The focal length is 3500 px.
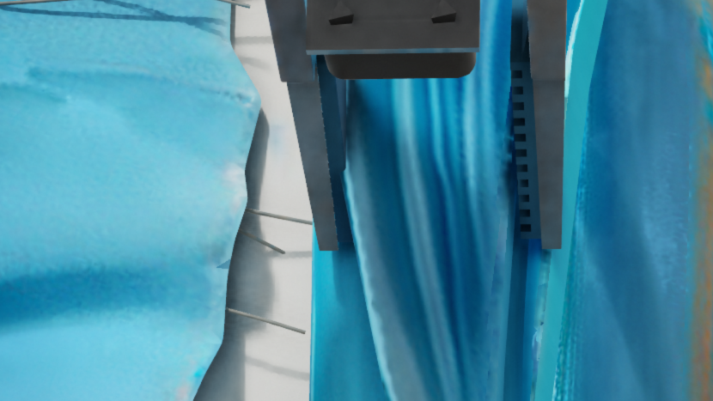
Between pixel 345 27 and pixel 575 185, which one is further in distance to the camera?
pixel 575 185

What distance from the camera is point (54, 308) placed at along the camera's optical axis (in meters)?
0.72

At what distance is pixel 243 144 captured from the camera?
752mm

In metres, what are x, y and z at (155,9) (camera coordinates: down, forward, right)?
(-0.041, 0.759, -0.043)

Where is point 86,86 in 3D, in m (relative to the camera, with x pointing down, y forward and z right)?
(-0.024, 0.745, -0.057)

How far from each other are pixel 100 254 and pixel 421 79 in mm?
119

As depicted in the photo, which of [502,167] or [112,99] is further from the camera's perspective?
[112,99]

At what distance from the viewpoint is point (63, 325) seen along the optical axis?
72.4 centimetres

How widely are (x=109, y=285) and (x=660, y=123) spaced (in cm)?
12.0

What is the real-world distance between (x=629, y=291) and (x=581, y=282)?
11mm

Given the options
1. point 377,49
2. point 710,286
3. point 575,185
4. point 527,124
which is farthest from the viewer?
point 710,286

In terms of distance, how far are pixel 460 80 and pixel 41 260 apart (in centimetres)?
12.7

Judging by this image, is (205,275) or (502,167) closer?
(502,167)

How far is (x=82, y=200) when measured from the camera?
2.400ft

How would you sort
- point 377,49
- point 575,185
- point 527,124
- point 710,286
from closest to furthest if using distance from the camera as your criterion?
point 377,49 → point 527,124 → point 575,185 → point 710,286

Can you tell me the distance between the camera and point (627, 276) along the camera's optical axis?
0.73 meters

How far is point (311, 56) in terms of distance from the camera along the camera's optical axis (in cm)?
60.5

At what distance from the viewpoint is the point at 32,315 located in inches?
28.50

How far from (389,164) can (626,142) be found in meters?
0.12

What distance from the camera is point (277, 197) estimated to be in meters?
0.76

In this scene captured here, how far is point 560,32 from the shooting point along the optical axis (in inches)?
23.51

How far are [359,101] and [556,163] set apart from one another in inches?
1.48

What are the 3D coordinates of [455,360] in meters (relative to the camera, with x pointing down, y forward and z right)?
(0.029, 0.630, 0.018)
